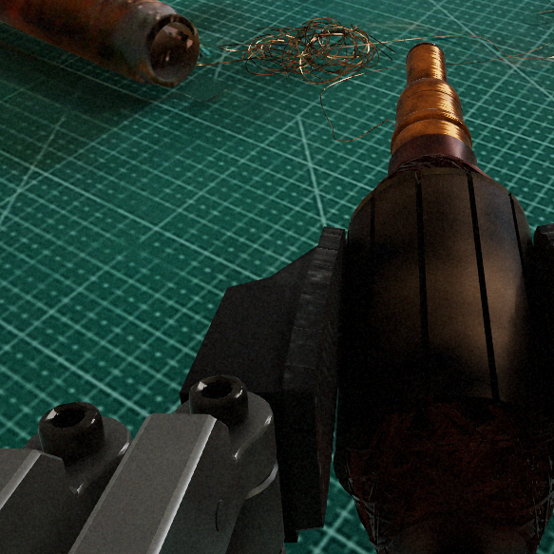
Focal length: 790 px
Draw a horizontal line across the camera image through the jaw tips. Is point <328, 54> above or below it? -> above
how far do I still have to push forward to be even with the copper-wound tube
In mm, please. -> 165
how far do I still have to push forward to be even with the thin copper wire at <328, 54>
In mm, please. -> 169
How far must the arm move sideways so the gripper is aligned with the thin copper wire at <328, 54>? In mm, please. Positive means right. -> -32
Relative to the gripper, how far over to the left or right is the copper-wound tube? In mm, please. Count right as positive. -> -122
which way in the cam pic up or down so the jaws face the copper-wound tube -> up
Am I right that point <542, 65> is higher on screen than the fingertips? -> yes
